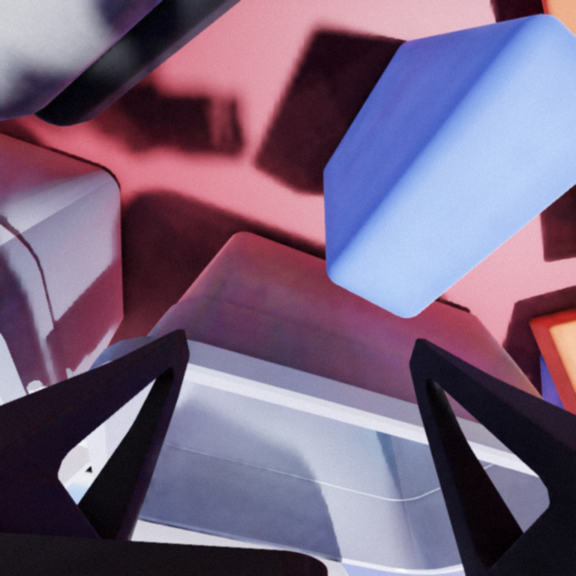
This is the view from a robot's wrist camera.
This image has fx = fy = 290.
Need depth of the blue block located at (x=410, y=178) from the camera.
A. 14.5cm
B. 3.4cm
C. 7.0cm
A

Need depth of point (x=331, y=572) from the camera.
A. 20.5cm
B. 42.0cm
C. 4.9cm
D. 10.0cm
B

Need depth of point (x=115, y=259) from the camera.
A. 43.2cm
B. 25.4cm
A

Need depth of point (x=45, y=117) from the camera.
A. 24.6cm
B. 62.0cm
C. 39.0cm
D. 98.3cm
A

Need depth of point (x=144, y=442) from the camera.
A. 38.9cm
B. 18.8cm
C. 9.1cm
C

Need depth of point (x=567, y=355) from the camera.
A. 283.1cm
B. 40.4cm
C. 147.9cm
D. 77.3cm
B

